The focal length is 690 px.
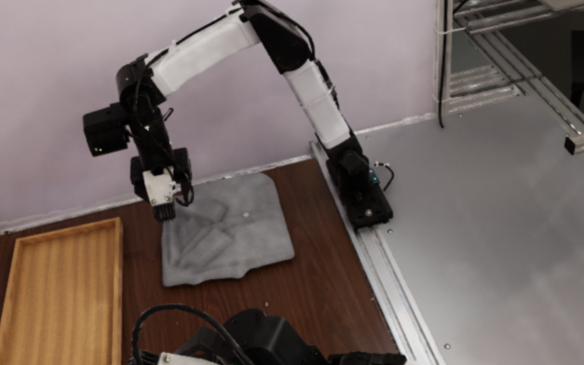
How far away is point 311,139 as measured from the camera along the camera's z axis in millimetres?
1549

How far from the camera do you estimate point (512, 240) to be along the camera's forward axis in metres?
1.24

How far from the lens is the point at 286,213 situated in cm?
137.2

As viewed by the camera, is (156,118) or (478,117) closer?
(156,118)

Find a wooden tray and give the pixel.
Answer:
(17, 249)

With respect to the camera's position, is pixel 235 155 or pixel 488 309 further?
pixel 235 155

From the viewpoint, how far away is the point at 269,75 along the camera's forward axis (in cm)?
142.4

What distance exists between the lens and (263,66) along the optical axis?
1.41 m

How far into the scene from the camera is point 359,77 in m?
1.48

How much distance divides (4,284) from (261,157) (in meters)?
0.59

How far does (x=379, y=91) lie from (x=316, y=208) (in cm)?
32.1

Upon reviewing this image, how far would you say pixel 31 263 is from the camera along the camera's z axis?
4.408 ft

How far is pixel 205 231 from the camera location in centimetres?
133.0

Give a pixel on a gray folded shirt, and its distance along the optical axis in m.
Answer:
[219,240], 1.295 m

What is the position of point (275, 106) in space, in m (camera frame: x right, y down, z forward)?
(-0.036, -0.163, 1.474)

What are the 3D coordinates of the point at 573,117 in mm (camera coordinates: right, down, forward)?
(616, -142, 1498)

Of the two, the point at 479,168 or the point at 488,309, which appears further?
the point at 479,168

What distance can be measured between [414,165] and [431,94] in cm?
20.7

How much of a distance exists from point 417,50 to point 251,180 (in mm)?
452
